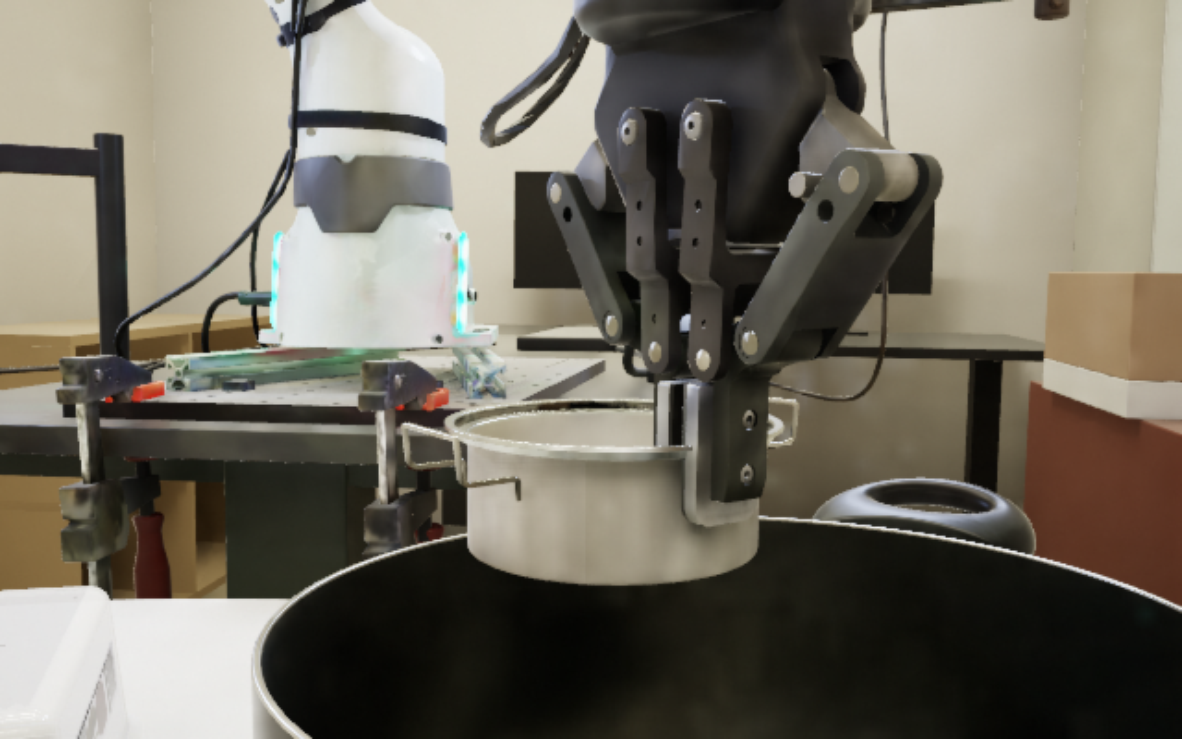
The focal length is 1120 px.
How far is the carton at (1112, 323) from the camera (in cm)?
184.2
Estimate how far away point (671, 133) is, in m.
0.285
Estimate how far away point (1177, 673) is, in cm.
29.9
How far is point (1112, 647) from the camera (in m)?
0.325
